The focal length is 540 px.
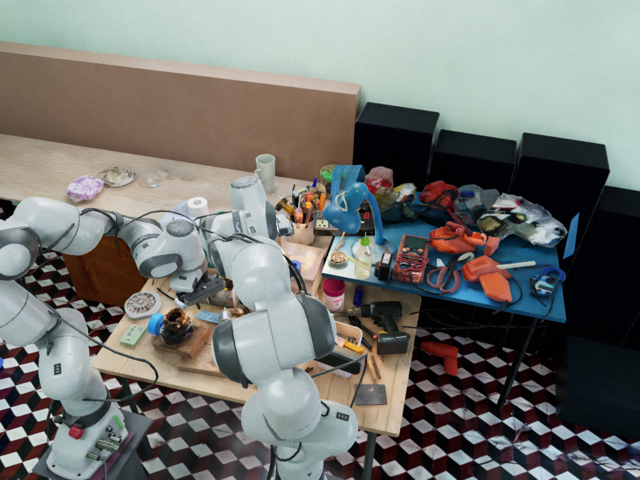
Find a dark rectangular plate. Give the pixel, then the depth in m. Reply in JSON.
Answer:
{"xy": [365, 397], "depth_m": 1.645}

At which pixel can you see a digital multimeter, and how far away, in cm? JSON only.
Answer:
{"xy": [414, 250], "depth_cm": 181.1}

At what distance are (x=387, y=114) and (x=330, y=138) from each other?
0.893 feet

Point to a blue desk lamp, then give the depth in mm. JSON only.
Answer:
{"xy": [338, 217], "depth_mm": 1664}

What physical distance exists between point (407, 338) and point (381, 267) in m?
0.245

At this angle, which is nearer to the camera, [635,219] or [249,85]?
[635,219]

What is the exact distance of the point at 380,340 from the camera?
173.6 cm

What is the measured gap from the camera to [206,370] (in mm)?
1689

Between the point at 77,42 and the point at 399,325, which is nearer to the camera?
the point at 399,325

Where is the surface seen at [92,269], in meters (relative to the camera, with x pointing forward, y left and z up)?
(2.471, 1.037, -0.132)

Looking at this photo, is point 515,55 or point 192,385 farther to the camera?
point 515,55

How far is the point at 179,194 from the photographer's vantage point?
2.333m

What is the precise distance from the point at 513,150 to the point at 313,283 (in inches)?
35.85

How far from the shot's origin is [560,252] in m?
2.135

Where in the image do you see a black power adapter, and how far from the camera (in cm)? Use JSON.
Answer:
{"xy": [383, 268], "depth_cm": 172.3}

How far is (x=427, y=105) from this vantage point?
7.072 feet

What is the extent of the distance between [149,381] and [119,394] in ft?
2.427

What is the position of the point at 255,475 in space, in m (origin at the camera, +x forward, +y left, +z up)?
(2.058, 0.245, -0.892)

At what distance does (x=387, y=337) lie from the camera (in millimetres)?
1744

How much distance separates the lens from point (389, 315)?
6.069 ft

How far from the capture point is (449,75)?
6.745ft
